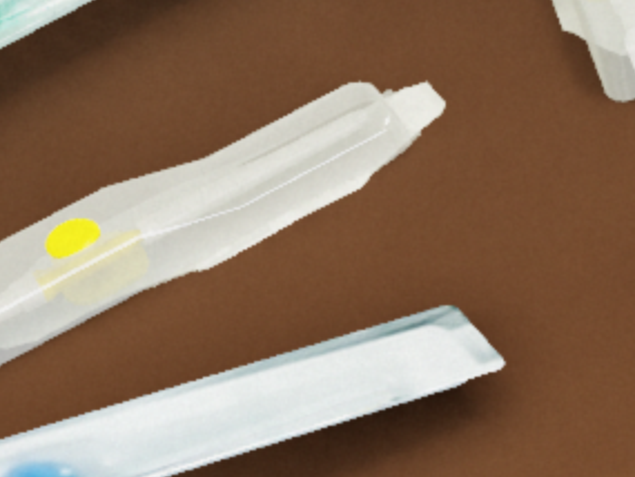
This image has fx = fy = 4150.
**Question:** What's the z-distance of the spot at pixel 451,188 from the camera? (in centimetres)
**Answer:** 88.9 cm.

**Question:** what depth is the spot at pixel 76,413 at
(in centimetres)
**Answer:** 86.9 cm.

**Question:** How far away does the spot at pixel 50,250 sit from the point where this was shot? (in centimetres)
**Answer:** 89.2 cm.

**Question:** Estimate the camera's range to the spot at pixel 460,404. (in centimetres)
**Answer:** 83.7 cm.

**Question:** Find out if the spot at pixel 337,299 is farther than 200 cm from the camera
**Answer:** Nope.

**Question:** Checking: how far is the spot at pixel 497,219 from my camera right now? (in centimetres)
**Answer:** 87.7 cm.

**Question:** depth of the spot at pixel 431,3
(in centimetres)
**Answer:** 94.1 cm.

